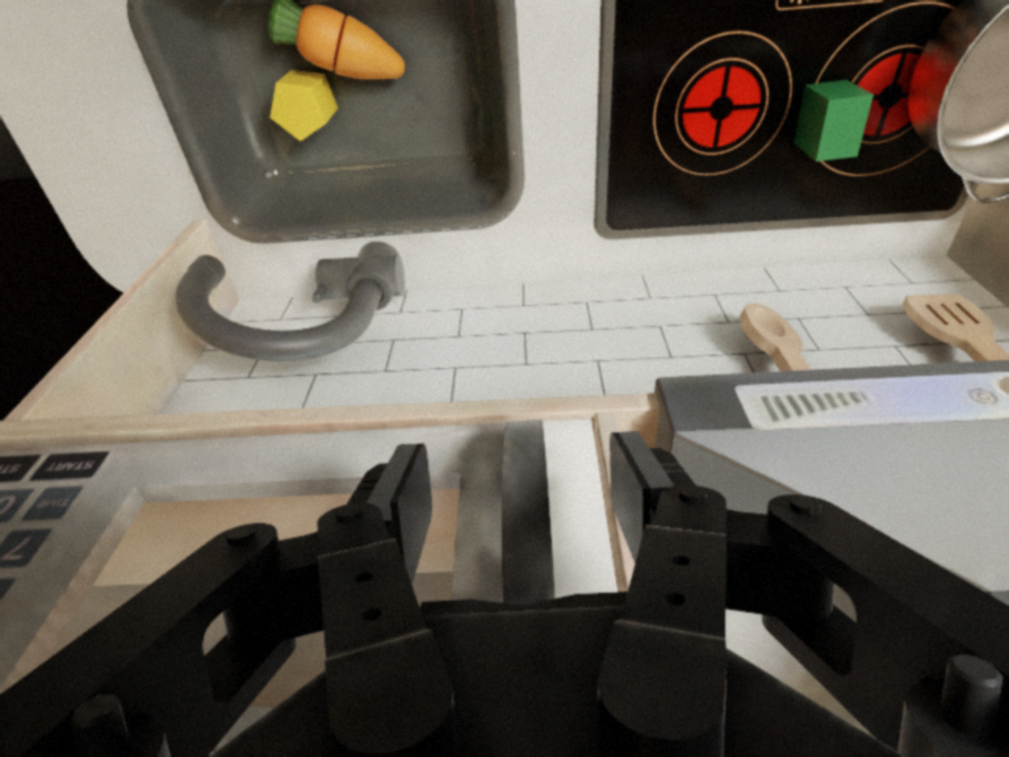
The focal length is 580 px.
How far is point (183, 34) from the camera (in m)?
0.388
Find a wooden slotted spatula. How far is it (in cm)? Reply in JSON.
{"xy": [974, 335], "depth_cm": 35.6}
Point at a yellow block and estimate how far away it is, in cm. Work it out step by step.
Location: (310, 105)
Endpoints: (282, 127), (324, 73)
Size in the image = √((324 − 282)² + (127 − 73)²) = 68 px
Actual size ≈ 5.3 cm
Depth = focal length × actual size ÷ size in the image = 580 × 5.3 ÷ 68 = 45.2 cm
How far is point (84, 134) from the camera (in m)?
0.409
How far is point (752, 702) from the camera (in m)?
0.065
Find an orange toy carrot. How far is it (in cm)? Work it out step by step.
Location: (381, 61)
Endpoints: (337, 44), (401, 58)
Size in the image = √((401 − 337)² + (58 − 44)²) = 66 px
Actual size ≈ 4.5 cm
Depth = focal length × actual size ÷ size in the image = 580 × 4.5 ÷ 66 = 39.5 cm
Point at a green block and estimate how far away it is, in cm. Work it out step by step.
Location: (834, 117)
Endpoints: (825, 160), (841, 80)
Size in the image = √((841 − 825)² + (160 − 80)²) = 82 px
Actual size ≈ 5.3 cm
Depth = focal length × actual size ÷ size in the image = 580 × 5.3 ÷ 82 = 37.5 cm
